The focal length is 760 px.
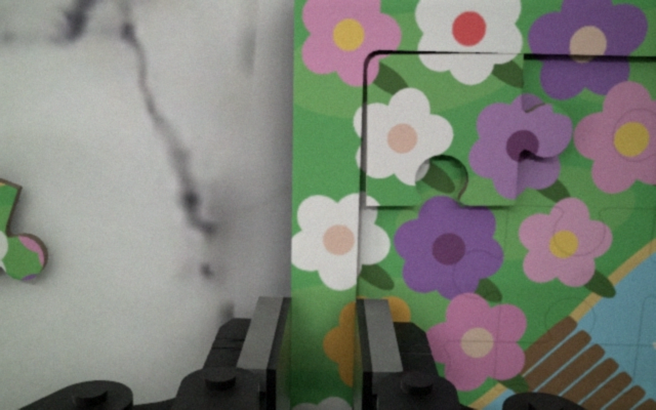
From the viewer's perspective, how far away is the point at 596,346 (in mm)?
162

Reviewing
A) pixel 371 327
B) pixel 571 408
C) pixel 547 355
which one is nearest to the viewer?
pixel 571 408

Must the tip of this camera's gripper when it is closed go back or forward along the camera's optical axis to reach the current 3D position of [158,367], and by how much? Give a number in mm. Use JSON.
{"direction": "forward", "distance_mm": 26}

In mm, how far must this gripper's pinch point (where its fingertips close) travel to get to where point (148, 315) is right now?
47

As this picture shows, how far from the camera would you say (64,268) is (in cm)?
17.5

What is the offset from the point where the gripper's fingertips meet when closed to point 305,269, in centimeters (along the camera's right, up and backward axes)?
(-0.3, 1.7, -0.2)

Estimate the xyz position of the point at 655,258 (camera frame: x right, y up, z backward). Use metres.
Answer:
(0.068, -0.011, -0.158)

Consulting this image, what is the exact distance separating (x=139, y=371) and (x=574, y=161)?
110 millimetres

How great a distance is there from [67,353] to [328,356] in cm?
6.4

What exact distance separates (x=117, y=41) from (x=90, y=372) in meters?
0.08

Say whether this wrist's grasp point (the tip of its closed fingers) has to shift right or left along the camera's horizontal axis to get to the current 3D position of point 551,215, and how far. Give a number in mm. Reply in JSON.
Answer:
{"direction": "right", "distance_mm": 47}

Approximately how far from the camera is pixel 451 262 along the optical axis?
15.8cm

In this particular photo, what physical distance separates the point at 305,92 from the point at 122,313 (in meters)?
0.07

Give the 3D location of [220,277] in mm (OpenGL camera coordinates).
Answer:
(-25, -17, -175)

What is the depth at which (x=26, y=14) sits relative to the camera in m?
0.16

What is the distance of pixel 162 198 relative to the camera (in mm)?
169

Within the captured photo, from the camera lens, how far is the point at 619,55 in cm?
14.8

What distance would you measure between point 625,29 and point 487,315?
0.208ft

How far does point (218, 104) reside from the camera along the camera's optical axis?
165 mm

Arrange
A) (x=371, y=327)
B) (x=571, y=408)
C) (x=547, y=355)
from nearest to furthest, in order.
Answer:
1. (x=571, y=408)
2. (x=371, y=327)
3. (x=547, y=355)

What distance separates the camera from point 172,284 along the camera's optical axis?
6.89 inches

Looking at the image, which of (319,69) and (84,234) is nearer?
(319,69)

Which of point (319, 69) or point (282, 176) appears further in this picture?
point (282, 176)

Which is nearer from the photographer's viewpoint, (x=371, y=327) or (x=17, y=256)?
(x=371, y=327)

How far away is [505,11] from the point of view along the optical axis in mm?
144

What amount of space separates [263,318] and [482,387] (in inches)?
2.10

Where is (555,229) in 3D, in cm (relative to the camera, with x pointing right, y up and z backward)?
(4.7, -0.5, -15.6)
